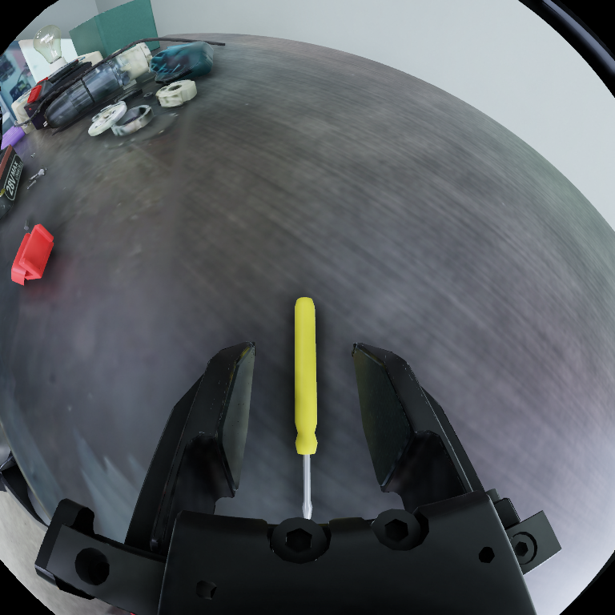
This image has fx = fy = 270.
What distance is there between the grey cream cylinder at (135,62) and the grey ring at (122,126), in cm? About 15.5 cm.
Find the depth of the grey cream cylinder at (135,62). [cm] Maybe 18.9 cm.
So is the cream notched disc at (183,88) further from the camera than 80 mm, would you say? yes
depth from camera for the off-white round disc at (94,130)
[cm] 15.9 cm.
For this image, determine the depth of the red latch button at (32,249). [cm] The red latch button at (32,249) sits about 10.1 cm away.
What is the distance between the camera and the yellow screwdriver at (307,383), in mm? Its depth is about 99 mm.
